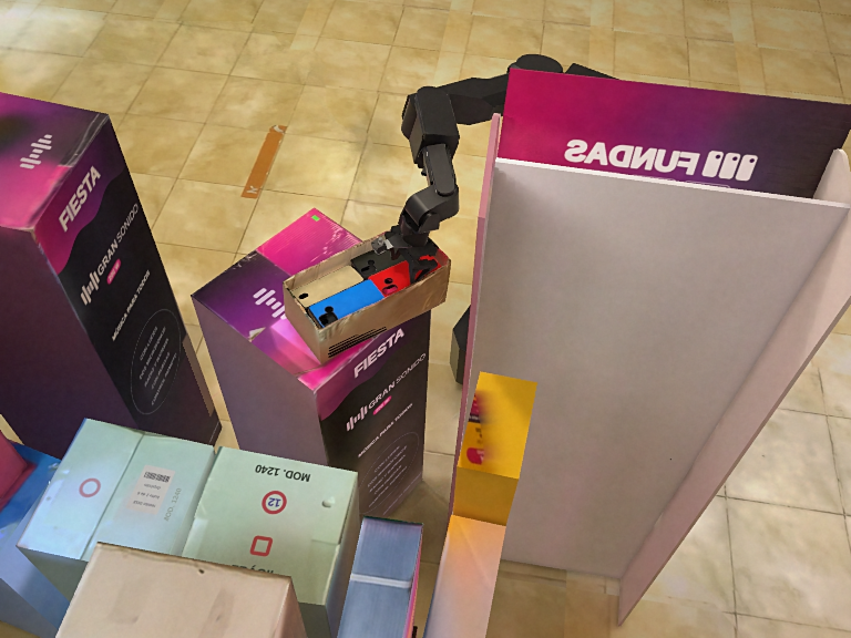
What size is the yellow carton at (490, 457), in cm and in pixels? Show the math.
True size ≈ 26.9 cm
Edges: (478, 520), (507, 376)
Size in pixels = √((507 − 478)² + (520 − 376)²) = 147 px
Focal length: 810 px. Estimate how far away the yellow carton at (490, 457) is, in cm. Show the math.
Distance = focal length × true size / size in pixels = 810 × 26.9 / 147 = 148.2 cm
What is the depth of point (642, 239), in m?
1.381
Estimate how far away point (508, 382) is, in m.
1.437
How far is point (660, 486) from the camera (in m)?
2.051
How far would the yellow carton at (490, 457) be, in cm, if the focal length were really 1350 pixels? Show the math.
Distance = focal length × true size / size in pixels = 1350 × 26.9 / 147 = 247.0 cm
